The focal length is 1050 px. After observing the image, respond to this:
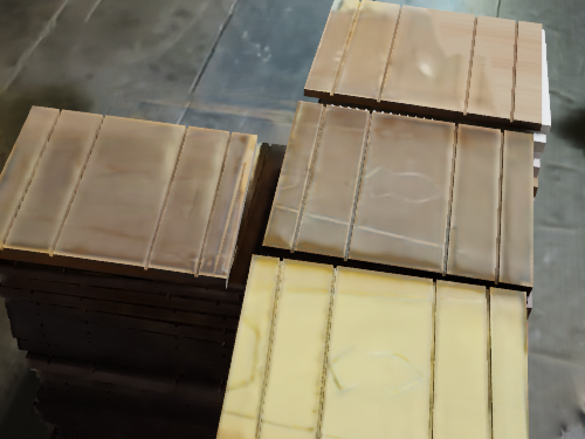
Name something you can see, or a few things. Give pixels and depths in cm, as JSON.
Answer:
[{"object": "brown panel", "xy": [133, 200], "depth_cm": 57.8}, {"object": "pinkish-tan panel", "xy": [400, 45], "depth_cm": 65.9}]

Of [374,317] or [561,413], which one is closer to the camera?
[374,317]

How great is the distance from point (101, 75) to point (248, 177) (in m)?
0.692

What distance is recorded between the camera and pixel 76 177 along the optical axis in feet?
1.930

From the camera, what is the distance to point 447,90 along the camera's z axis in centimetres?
62.4

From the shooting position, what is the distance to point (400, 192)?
0.565 metres

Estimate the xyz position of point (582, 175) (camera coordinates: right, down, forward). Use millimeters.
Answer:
(326, -50, 1179)

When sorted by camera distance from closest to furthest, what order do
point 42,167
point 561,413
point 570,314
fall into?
point 42,167 < point 561,413 < point 570,314

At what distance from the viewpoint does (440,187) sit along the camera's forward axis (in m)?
0.569

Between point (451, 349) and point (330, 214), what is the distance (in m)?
0.100

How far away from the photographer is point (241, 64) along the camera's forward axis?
128.1cm

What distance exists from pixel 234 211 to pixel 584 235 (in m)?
0.630

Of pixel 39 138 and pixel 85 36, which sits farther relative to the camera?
pixel 85 36

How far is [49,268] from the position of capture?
562 millimetres

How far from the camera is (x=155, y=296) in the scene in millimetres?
566

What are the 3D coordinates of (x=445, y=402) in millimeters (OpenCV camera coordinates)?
(70, 84, 480)

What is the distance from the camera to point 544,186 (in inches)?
45.66

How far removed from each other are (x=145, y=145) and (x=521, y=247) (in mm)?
223
